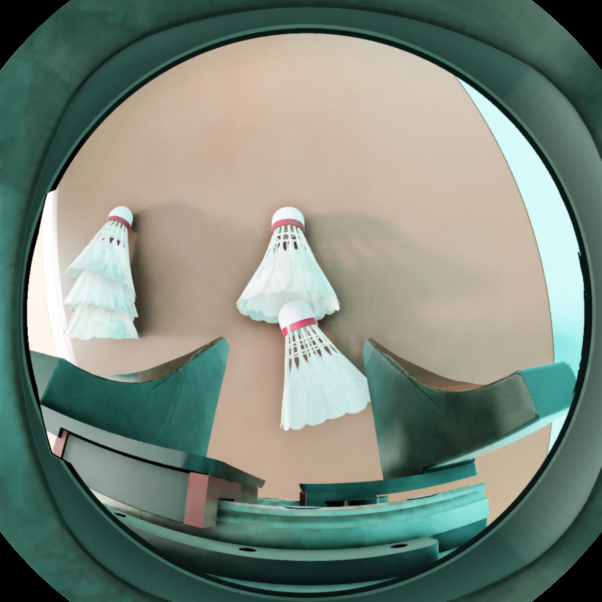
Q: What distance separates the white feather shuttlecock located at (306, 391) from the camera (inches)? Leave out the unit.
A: 5.4
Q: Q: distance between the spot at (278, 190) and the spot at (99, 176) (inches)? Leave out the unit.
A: 7.8
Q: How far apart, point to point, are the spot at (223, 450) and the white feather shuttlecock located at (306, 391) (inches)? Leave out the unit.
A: 4.5
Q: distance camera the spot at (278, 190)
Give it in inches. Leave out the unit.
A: 7.3
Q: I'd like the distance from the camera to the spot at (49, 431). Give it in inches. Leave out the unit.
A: 1.0
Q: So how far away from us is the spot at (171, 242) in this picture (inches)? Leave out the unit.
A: 7.5
